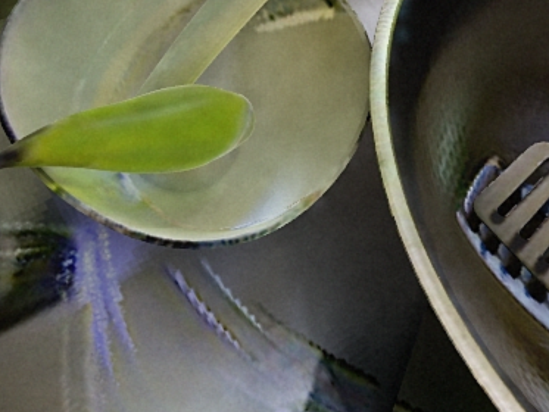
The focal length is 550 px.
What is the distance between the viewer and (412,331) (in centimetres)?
27.9

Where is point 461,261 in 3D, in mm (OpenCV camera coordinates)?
(80, 24, 260)

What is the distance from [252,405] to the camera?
0.825 feet

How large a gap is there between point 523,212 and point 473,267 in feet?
0.124

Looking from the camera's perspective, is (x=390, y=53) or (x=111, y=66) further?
(x=111, y=66)

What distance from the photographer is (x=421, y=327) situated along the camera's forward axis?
0.274m

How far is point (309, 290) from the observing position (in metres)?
0.274

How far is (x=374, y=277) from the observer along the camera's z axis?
28.3 cm

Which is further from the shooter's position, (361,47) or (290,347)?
(290,347)

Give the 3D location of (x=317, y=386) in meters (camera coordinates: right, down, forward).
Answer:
(0.018, 0.081, 0.260)

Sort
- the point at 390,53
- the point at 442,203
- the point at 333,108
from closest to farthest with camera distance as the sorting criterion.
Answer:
the point at 390,53
the point at 333,108
the point at 442,203

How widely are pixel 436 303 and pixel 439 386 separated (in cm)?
10.4

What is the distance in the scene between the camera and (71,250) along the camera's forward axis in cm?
25.4

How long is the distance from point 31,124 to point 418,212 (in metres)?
0.158

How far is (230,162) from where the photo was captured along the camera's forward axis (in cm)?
27.6

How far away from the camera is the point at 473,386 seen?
0.878 feet

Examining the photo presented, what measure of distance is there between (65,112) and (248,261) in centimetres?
11.3

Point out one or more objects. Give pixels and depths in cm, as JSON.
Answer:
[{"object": "green pepper", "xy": [90, 140], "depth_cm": 17.6}]
